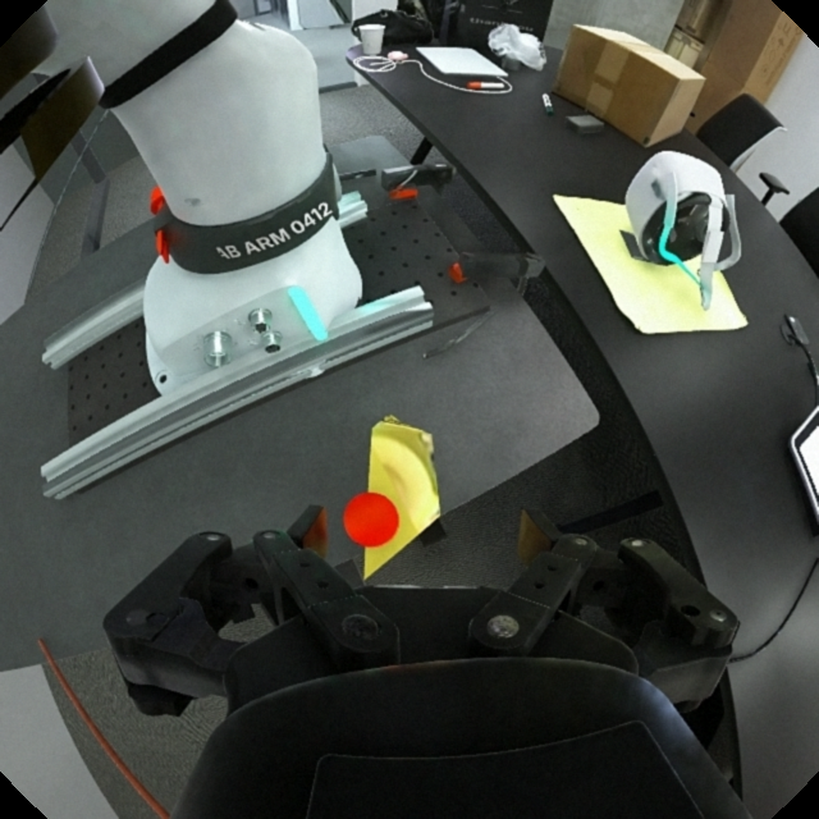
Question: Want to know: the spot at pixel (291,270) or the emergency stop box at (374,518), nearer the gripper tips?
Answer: emergency stop box at (374,518)

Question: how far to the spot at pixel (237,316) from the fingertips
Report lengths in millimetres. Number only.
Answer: 189

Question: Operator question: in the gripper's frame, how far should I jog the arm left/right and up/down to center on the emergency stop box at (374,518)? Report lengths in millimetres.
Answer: left 26 and down 17

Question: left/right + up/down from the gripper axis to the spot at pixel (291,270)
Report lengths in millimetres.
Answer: left 84 and up 135

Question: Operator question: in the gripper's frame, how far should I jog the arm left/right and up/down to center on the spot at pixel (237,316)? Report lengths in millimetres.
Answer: left 129 and up 108

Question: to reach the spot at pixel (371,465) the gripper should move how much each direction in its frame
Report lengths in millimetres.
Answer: left 30, up 8 and forward 72

